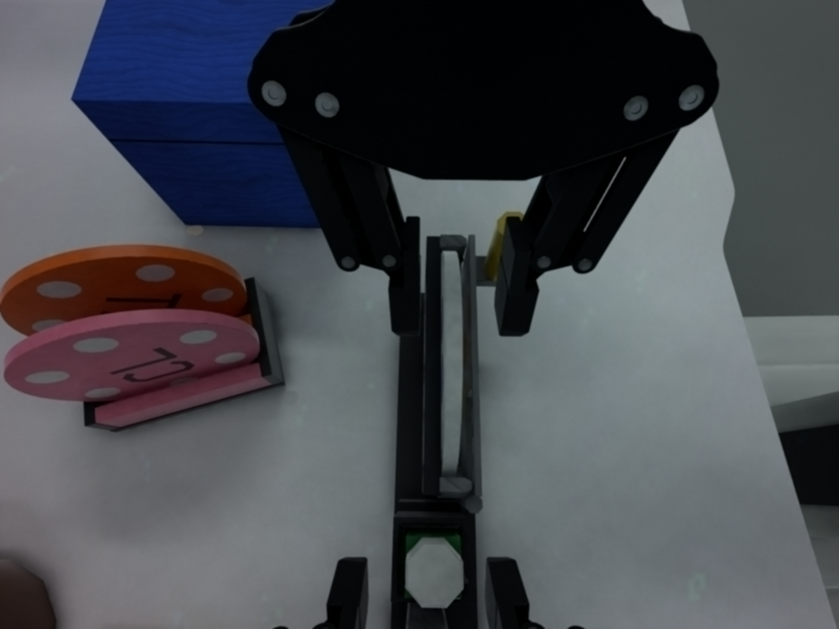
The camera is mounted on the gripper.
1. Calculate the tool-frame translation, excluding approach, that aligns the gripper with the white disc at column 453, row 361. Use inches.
The in-plane displacement from the gripper axis to the white disc at column 453, row 361 amounts to 0.4 inches to the right and 2.1 inches up.
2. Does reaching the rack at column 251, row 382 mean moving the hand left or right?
To grasp the rack at column 251, row 382, the jaws have to slide left.
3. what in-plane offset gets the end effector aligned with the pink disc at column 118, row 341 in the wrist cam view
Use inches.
In the wrist camera view, aligning the jaws with the pink disc at column 118, row 341 takes a move of 5.0 inches to the left and 2.1 inches up.
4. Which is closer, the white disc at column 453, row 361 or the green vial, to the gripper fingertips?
In the comparison of the white disc at column 453, row 361 and the green vial, the gripper's nearest is the green vial.
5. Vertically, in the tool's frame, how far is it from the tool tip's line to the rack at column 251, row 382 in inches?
In the gripper frame, the vertical correction needed to align with the rack at column 251, row 382 is 0.5 inches up.
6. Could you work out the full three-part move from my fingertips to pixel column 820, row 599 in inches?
My fingers reach pixel column 820, row 599 once I move 8.2 inches to the right, 3.7 inches down and 3.5 inches forward.
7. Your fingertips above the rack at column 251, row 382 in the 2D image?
No.
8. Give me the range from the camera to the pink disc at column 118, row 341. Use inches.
The estimated depth of the pink disc at column 118, row 341 from the camera is 7.5 inches.
